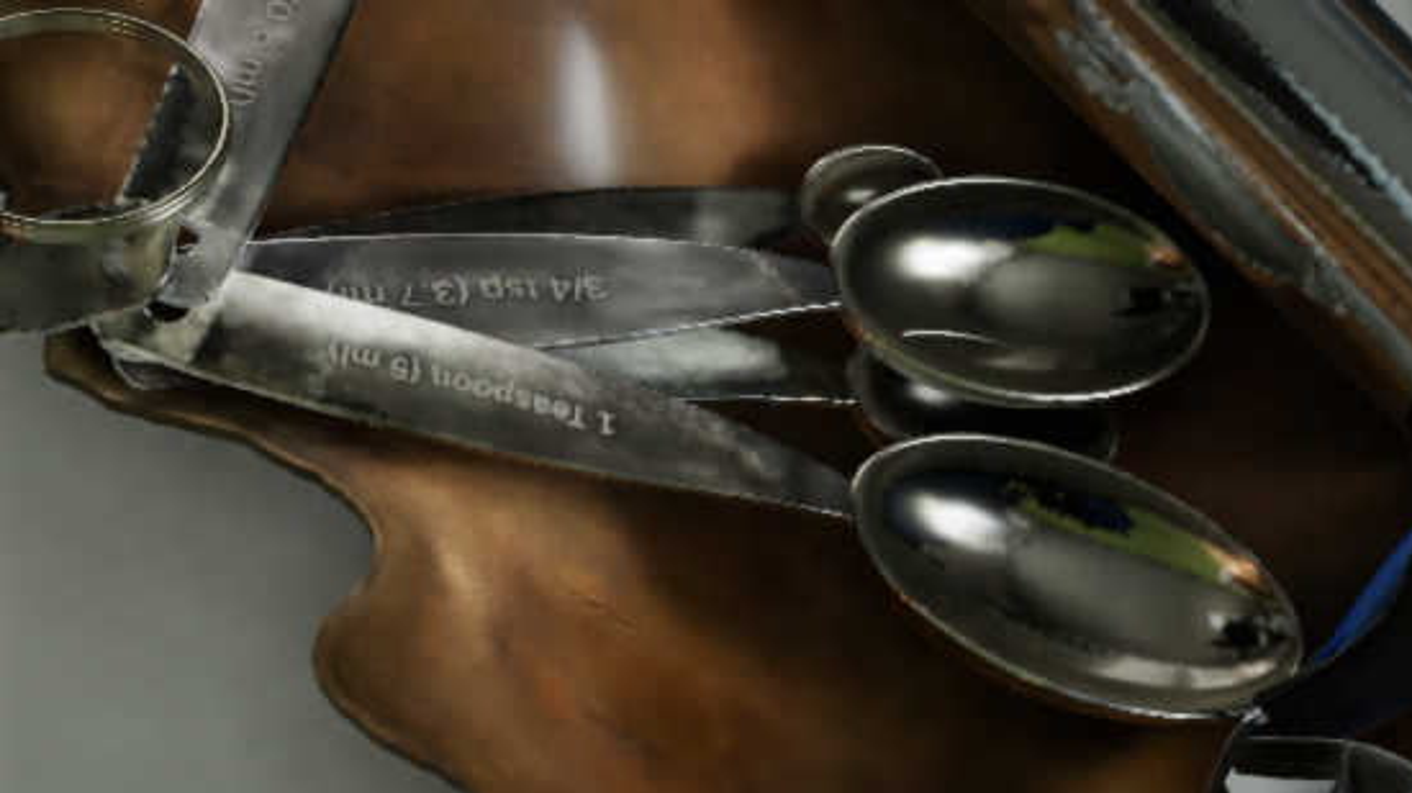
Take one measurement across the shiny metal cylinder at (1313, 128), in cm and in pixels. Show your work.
Real span ~ 3.0 cm
Endpoints: (1204, 235), (1409, 36)
Apparent span = sqrt((1409 - 1204)**2 + (235 - 36)**2) = 286 px
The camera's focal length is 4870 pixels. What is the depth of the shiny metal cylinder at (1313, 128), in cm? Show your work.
Depth = focal length * real span / apparent span = 4870 * 3.0 / 286 = 51.1 cm
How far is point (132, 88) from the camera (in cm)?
47.9
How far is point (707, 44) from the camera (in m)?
0.515
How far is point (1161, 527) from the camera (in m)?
0.503
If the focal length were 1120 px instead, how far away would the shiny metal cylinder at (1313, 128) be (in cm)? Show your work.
Depth = focal length * real span / apparent span = 1120 * 3.0 / 286 = 11.7 cm
